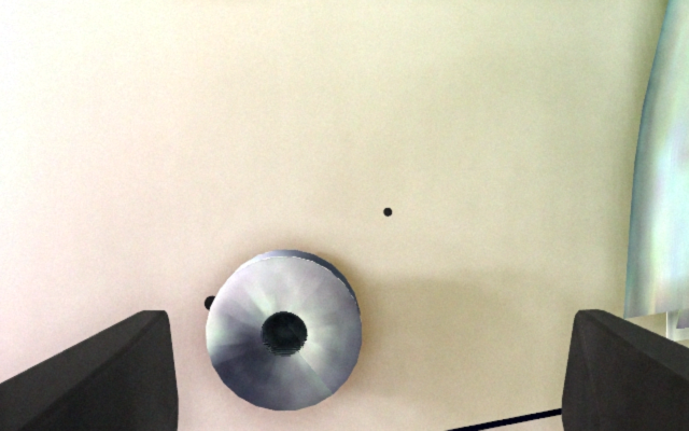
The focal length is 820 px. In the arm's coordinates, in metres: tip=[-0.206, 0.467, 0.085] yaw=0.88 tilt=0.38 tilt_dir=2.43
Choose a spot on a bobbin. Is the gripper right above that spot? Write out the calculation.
Bobbin: at (289, 325)
Going straight down, the gripper lands at: (363, 312)
Offset right in the picture ≈ -0.010 m
Offset up in the picture ≈ 0.000 m
Picture right, in the arm's axes = (cos(yaw), sin(yaw)) = (cos(0.88), sin(0.88)) = (0.637, 0.771)
Picture up, in the arm's axes = (-sin(yaw), cos(yaw)) = (-0.771, 0.637)
Move = offset right × picture right + offset up × picture up = -0.010 × (0.637, 0.771) + 0.000 × (-0.771, 0.637) = (-0.006, -0.008) m
Goal = tip + move = (-0.206, 0.467) + (-0.006, -0.008) = (-0.212, 0.459) m
Distance to move = √((-0.006)² + (-0.008)²) = 0.010 m
Lined up (within 0.02 m)? 0.010 < 0.02, so yes
